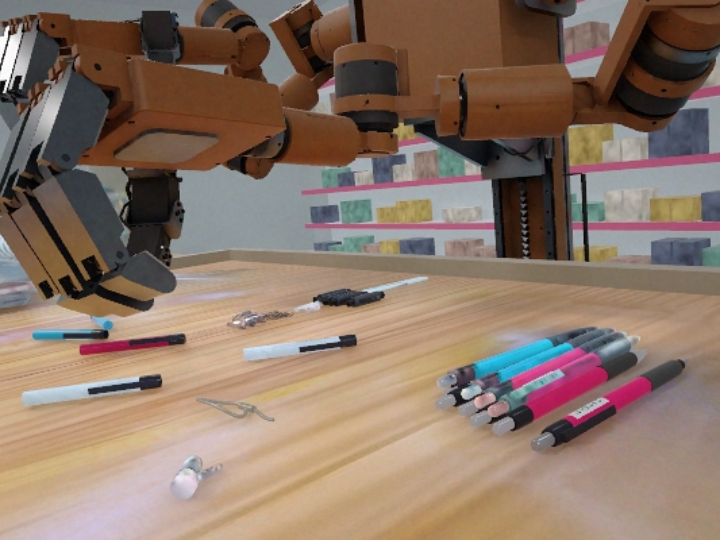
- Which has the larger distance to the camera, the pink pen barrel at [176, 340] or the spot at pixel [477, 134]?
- Between the spot at pixel [477, 134] and the pink pen barrel at [176, 340], the one that lies farther from the camera is the spot at pixel [477, 134].
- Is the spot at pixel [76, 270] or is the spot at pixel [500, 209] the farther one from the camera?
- In terms of distance to the camera, between the spot at pixel [76, 270] and the spot at pixel [500, 209] the larger belongs to the spot at pixel [500, 209].
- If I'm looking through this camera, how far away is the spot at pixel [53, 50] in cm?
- The range from the camera to the spot at pixel [53, 50] is 67.6 centimetres.
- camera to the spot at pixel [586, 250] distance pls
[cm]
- In this image, the depth of the spot at pixel [586, 250] is roughly 121.4 centimetres.
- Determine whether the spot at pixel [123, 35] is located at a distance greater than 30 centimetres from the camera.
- yes
